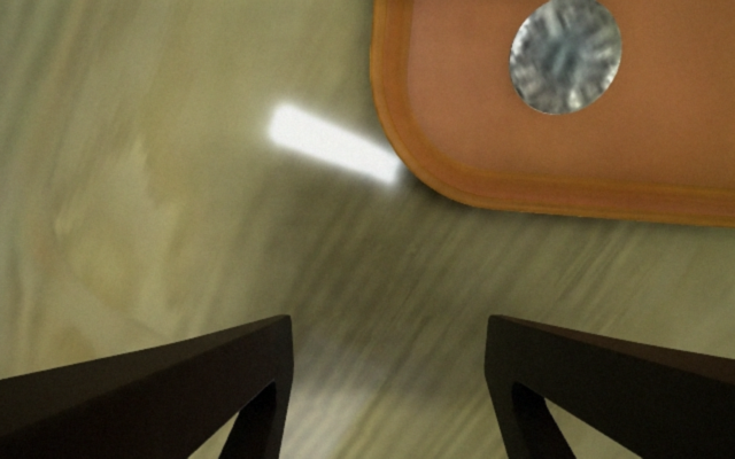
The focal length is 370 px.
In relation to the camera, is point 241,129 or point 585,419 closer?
point 585,419

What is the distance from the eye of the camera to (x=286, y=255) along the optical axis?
10.2cm

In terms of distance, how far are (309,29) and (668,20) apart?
0.272 feet

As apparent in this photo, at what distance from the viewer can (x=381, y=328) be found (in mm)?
108

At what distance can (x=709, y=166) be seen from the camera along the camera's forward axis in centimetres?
9.3

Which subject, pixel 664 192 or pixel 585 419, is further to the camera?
pixel 664 192

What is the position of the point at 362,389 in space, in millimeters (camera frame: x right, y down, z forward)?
(-2, 49, 113)

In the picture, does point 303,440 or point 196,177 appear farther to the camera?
point 303,440

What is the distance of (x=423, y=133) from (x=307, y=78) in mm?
32

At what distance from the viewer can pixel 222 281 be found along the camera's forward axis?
0.10 m

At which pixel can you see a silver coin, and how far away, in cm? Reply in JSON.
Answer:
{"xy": [567, 54], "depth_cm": 8.5}

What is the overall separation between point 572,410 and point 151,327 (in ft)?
0.36

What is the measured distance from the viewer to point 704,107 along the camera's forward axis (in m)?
0.09

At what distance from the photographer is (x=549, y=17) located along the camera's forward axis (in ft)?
0.27

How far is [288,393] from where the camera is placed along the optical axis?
0.07m

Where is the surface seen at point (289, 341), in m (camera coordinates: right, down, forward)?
(-0.016, 0.023, 0.076)

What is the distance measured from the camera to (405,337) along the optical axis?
10.8cm

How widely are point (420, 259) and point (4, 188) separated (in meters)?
0.11
